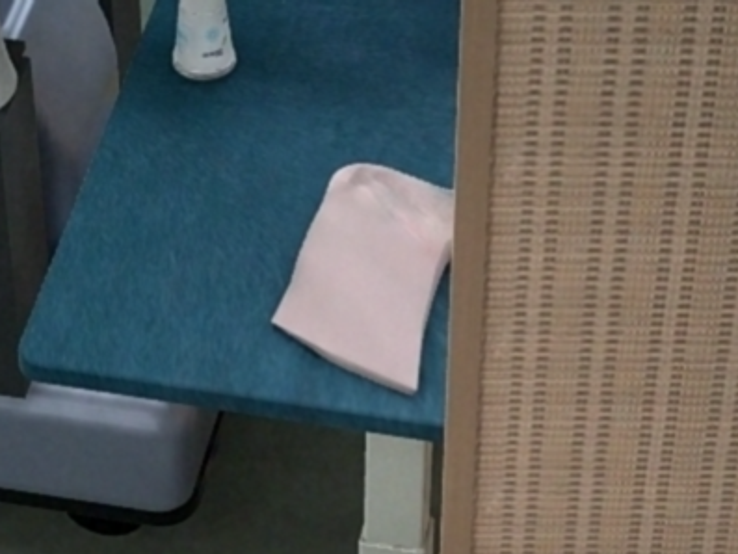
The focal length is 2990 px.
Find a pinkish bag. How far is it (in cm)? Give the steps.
Position in the image: (382, 233)
Edges: (301, 247), (434, 293)
Apparent span = sqrt((434 - 301)^2 + (293 - 247)^2) = 141 px
Real span: about 15.5 cm
Depth = focal length * real span / apparent span = 2990 * 15.5 / 141 = 328.7 cm
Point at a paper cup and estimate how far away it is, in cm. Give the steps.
Position in the image: (205, 34)
Edges: (176, 38), (230, 38)
Apparent span = 230 - 176 = 54 px
Real span: about 6.3 cm
Depth = focal length * real span / apparent span = 2990 * 6.3 / 54 = 348.8 cm
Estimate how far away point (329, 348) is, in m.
3.18
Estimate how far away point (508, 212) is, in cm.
262.7
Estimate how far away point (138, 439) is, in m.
3.78
